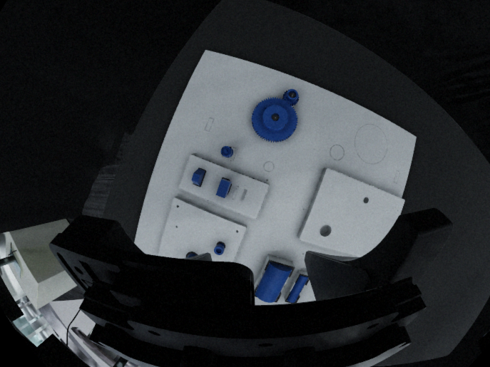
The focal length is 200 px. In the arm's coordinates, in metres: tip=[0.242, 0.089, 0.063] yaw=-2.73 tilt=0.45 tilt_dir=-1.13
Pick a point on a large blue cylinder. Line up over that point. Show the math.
Large blue cylinder: pixel (272, 288)
Going straight down, the gripper lands at: (258, 219)
Offset right in the image ≈ 0.017 m
Offset up in the image ≈ -0.091 m
Image right, in the arm's axes = (cos(yaw), sin(yaw)) = (cos(-2.73), sin(-2.73)) = (-0.916, -0.400)
Image up, in the arm's axes = (-sin(yaw), cos(yaw)) = (0.400, -0.916)
Move = offset right × image right + offset up × image up = 0.017 × (-0.916, -0.400) + (-0.091) × (0.400, -0.916) = (-0.052, 0.077) m
New position = tip + move = (0.242, 0.089) + (-0.052, 0.077) = (0.190, 0.166) m
Length of the move = √((-0.052)² + 0.077²) = 0.093 m
Lined up already (within 0.02 m)? 0.093 ≥ 0.02, so no
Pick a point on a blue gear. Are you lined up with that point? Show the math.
Blue gear: pixel (281, 127)
Going straight down, the gripper lands at: (258, 219)
Offset right in the image ≈ 0.033 m
Offset up in the image ≈ 0.122 m
Image right, in the arm's axes = (cos(yaw), sin(yaw)) = (cos(-2.73), sin(-2.73)) = (-0.916, -0.400)
Image up, in the arm's axes = (-sin(yaw), cos(yaw)) = (0.400, -0.916)
Move = offset right × image right + offset up × image up = 0.033 × (-0.916, -0.400) + 0.122 × (0.400, -0.916) = (0.019, -0.125) m
New position = tip + move = (0.242, 0.089) + (0.019, -0.125) = (0.261, -0.036) m
Length of the move = √(0.019² + (-0.125)²) = 0.126 m
Lined up (within 0.02 m)? 0.126 ≥ 0.02, so no
